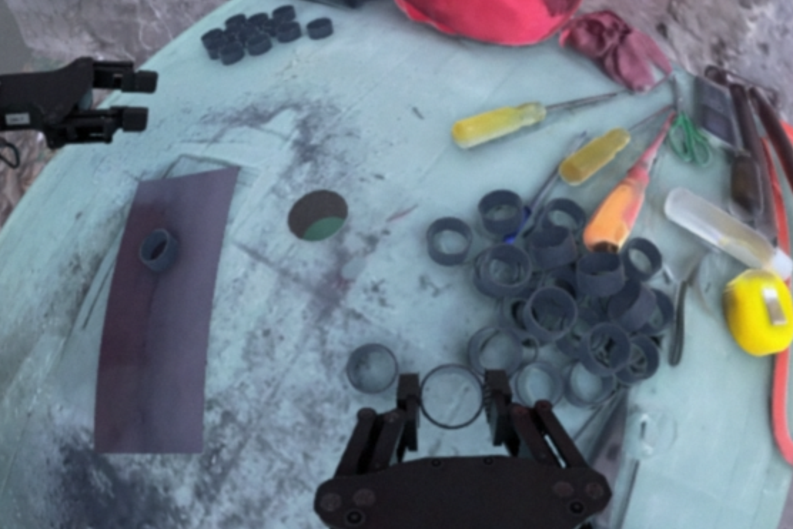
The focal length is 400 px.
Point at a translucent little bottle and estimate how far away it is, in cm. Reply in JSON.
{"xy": [738, 237], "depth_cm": 25.3}
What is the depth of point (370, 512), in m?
0.102
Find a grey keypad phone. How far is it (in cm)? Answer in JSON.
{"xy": [720, 127], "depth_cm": 32.0}
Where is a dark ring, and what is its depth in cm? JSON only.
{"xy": [438, 371], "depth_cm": 17.9}
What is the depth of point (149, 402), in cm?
21.4
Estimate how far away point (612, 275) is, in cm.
21.3
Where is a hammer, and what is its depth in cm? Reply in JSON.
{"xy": [746, 117], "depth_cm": 31.2}
